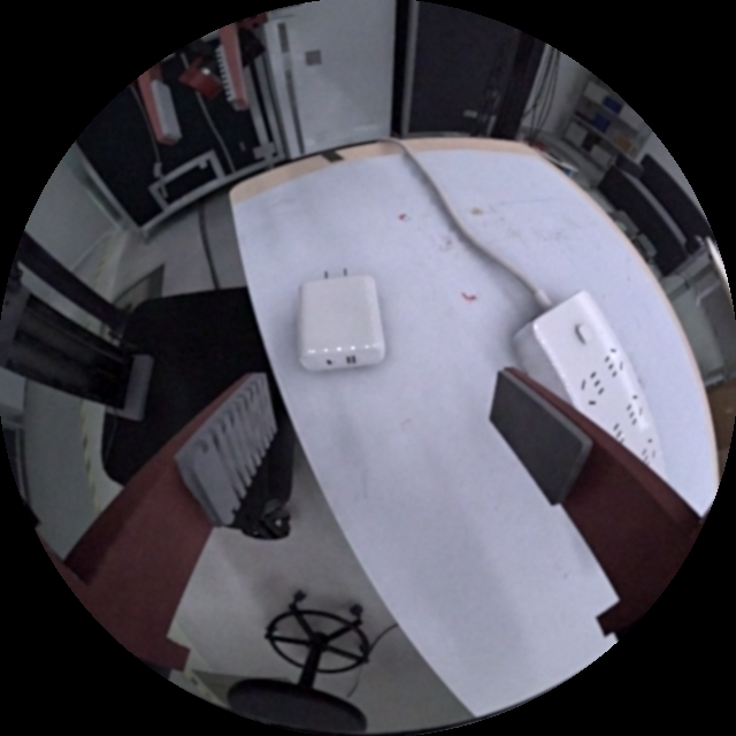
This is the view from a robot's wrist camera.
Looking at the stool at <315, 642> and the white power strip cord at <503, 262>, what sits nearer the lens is the white power strip cord.
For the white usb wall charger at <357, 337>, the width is 1.8 inches.
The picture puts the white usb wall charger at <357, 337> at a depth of 5.2 inches.
